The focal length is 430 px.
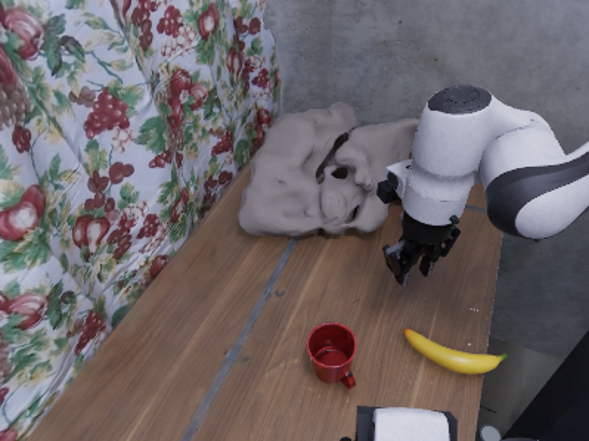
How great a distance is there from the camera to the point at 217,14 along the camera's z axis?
995 mm

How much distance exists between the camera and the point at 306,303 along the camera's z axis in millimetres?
950

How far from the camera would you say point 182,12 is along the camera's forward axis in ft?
2.912

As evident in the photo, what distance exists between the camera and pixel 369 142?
3.583 ft

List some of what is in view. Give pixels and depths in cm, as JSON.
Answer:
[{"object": "yellow banana", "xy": [453, 360], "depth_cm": 79.4}, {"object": "crumpled grey cloth", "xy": [287, 199], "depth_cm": 106.2}, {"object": "red cup", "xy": [331, 344], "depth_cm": 85.5}]

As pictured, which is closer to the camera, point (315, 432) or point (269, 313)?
point (315, 432)

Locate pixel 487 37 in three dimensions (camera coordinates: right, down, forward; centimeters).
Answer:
(47.4, -44.7, 104.3)

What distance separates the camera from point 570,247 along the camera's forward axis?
133.7 centimetres

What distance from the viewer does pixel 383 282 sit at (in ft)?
3.197

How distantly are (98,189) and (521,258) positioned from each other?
1318mm

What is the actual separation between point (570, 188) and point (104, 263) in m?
0.816

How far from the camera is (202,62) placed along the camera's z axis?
0.985m

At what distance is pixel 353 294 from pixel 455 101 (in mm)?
552

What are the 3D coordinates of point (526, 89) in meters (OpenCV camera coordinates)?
(0.592, -0.335, 1.084)

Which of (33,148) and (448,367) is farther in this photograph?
(448,367)

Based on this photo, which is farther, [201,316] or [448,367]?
[201,316]

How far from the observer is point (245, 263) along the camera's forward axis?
104.3 cm

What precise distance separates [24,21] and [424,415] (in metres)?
0.721
